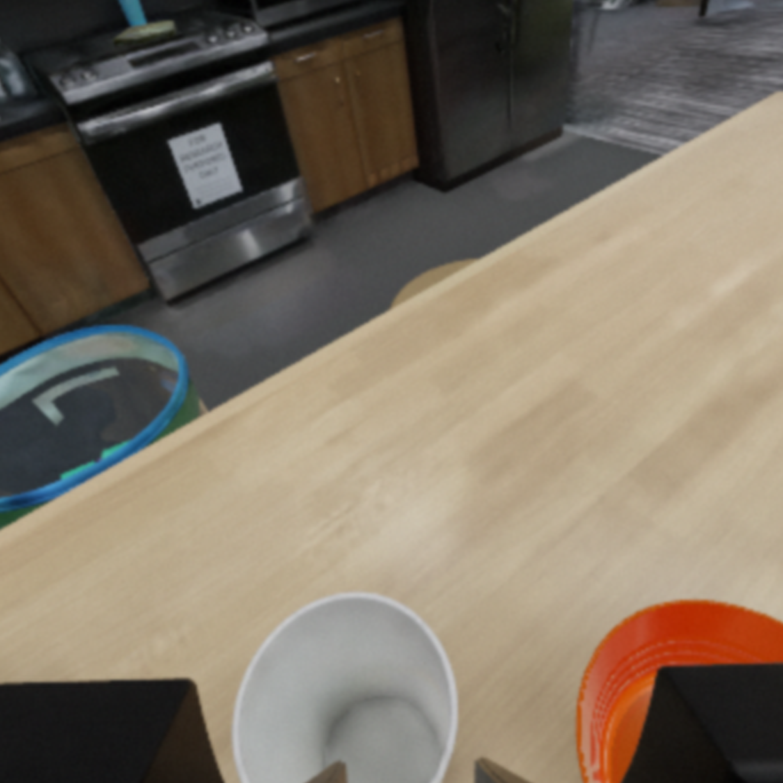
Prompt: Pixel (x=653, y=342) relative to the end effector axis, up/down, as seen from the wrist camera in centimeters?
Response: Up 4.0 centimeters

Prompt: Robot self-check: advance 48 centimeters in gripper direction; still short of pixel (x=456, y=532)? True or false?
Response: False

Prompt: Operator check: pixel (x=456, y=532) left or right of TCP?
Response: Right

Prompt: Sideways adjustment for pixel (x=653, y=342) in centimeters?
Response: Right 20.4 centimeters

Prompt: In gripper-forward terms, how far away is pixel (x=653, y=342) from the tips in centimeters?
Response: 31.7 centimeters

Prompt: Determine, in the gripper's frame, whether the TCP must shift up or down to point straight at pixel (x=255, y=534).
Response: Down

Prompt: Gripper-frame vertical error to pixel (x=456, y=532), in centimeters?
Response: Down 5.3 centimeters

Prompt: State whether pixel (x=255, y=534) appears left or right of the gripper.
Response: Left

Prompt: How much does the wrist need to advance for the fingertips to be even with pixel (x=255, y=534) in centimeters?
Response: 21.5 centimeters

